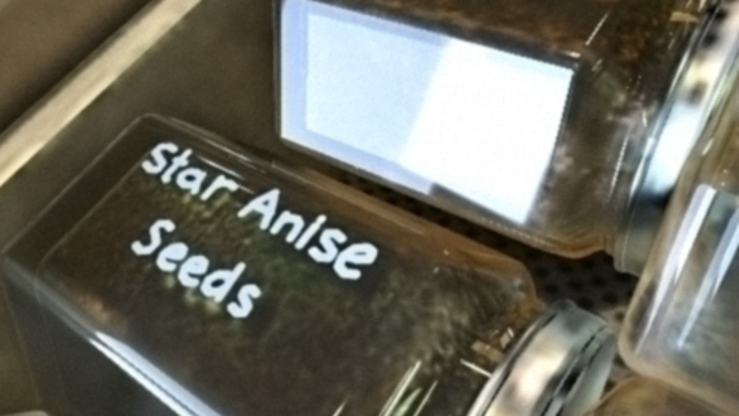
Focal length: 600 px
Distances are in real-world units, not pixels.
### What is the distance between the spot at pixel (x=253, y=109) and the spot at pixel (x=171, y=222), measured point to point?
Around 58 millimetres.

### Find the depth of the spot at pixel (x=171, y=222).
Around 103 millimetres.

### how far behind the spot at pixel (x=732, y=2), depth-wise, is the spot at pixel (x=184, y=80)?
Around 30 millimetres.

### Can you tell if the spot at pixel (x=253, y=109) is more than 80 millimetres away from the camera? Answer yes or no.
Yes.

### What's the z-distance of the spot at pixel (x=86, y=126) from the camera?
Around 120 millimetres.

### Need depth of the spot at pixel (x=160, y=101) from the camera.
Around 132 millimetres.

